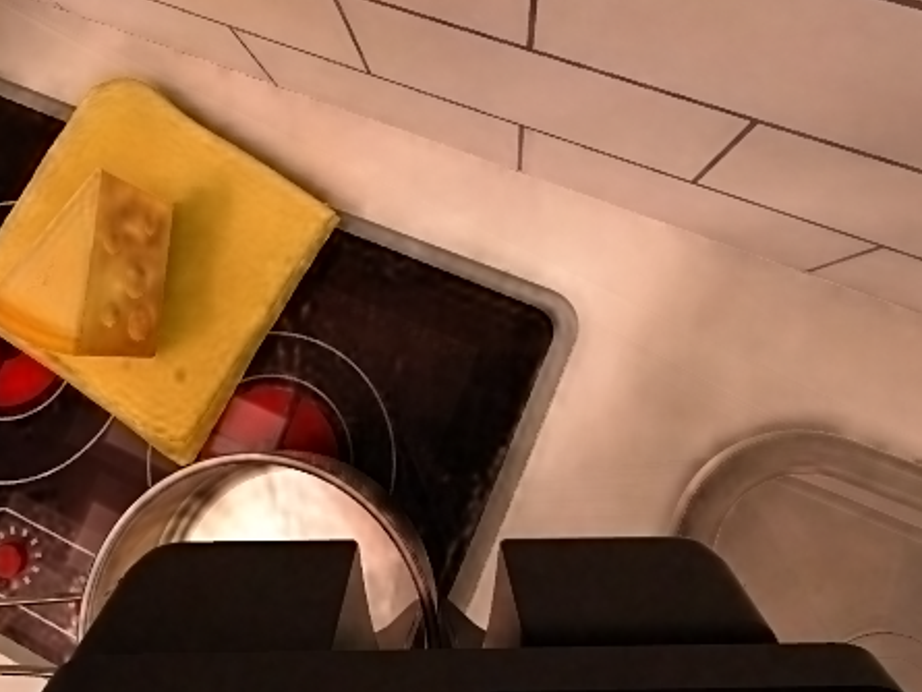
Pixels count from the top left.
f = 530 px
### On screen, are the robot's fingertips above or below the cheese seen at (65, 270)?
below

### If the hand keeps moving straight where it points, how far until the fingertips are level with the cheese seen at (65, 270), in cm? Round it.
4 cm

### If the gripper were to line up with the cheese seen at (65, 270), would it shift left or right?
left

